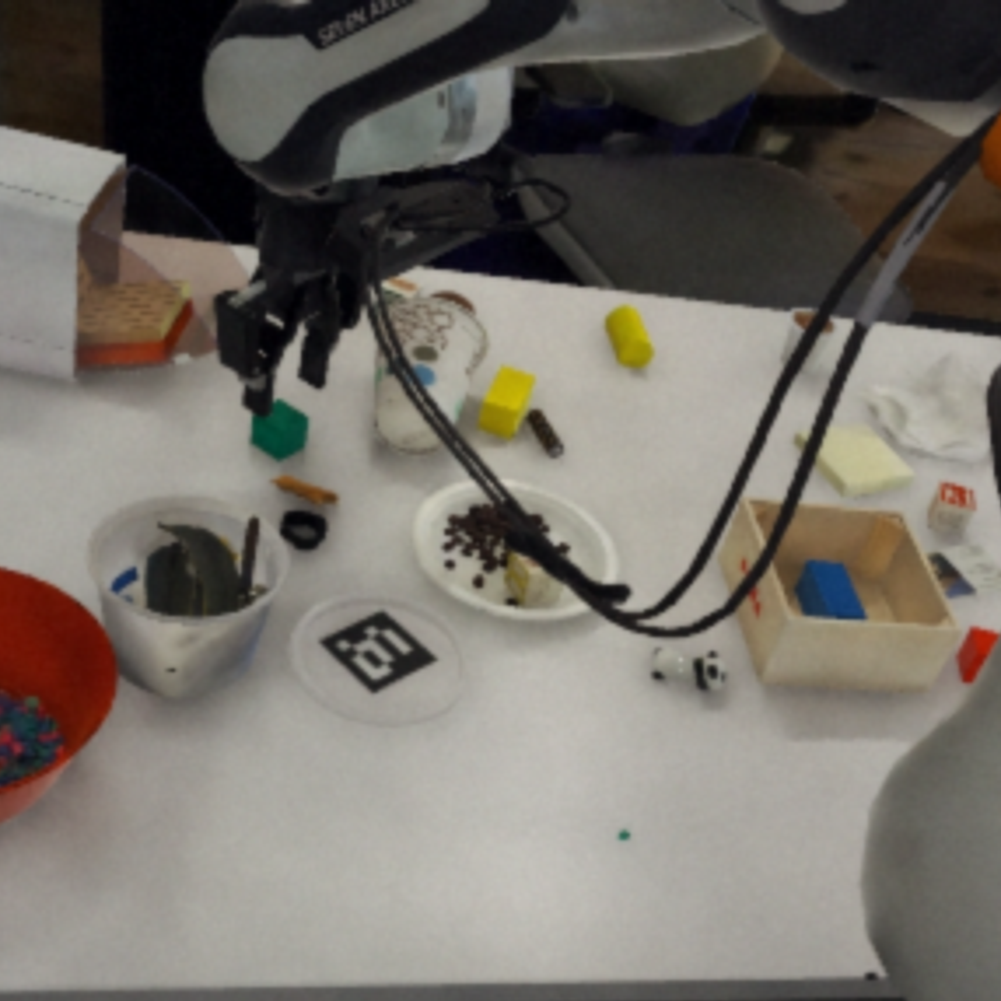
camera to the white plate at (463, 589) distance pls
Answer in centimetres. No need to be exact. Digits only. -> 98
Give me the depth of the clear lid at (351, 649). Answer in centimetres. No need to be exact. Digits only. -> 93
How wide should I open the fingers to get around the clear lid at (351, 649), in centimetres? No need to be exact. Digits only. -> 12
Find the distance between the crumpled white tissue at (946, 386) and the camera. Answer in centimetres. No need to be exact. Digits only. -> 134
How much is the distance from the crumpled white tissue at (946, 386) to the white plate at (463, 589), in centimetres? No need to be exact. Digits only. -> 58
